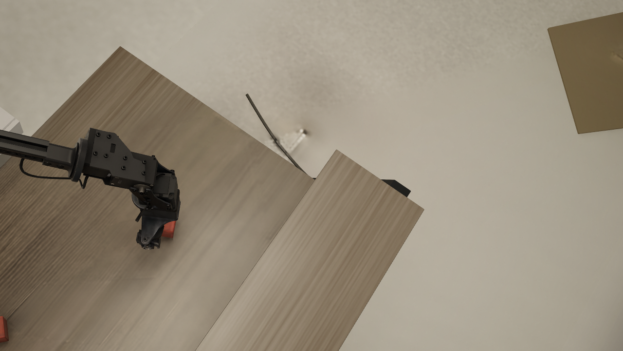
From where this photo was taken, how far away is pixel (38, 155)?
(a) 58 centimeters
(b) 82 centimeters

(b)

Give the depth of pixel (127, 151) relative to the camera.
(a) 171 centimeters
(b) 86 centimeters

(b)

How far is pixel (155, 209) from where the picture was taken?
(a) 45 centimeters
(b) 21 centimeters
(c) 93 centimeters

(c)

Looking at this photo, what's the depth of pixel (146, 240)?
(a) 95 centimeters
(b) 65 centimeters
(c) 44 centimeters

(a)

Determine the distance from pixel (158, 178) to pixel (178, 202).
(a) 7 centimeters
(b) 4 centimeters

(a)

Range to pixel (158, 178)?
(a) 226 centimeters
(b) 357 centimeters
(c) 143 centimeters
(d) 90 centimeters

(d)

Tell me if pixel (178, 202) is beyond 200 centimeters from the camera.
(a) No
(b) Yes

(a)

